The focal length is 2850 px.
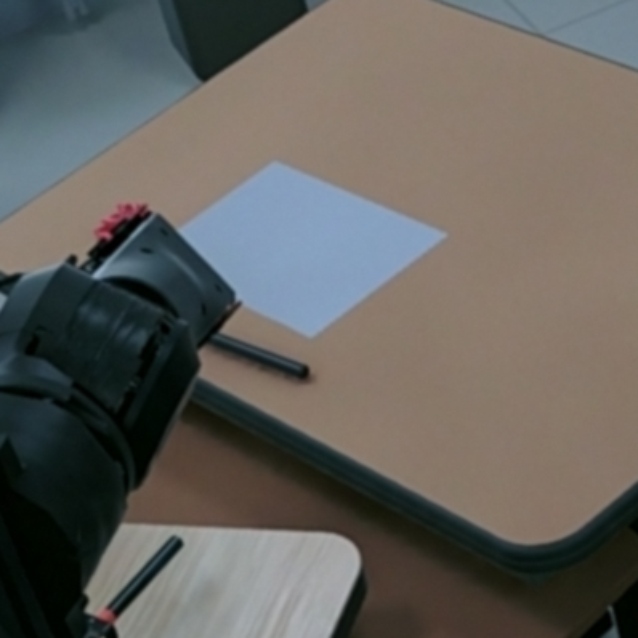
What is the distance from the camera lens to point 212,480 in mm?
2162

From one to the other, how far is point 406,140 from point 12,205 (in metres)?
1.546

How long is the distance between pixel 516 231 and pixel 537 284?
7.4 cm

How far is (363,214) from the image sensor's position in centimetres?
226.5

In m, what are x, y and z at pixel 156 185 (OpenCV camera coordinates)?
(-0.136, -0.112, 2.373)

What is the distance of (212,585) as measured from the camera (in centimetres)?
196.8

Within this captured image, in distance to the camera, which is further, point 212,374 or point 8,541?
point 212,374

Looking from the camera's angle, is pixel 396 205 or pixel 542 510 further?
pixel 396 205

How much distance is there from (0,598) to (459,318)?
2.979 ft

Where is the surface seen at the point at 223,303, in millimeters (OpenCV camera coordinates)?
(-52, -8, 1545)

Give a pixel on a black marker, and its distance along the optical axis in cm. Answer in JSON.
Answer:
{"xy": [228, 342], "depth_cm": 215.0}

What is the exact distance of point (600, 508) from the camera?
75.48 inches

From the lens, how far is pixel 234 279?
2.235 m

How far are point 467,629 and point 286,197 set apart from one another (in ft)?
1.581

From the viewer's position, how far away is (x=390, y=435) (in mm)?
2034

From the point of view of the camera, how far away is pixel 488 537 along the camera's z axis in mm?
1923

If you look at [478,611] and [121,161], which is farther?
[121,161]

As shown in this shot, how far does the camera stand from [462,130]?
7.633 feet

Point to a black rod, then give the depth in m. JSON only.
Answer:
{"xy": [137, 587], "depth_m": 1.929}
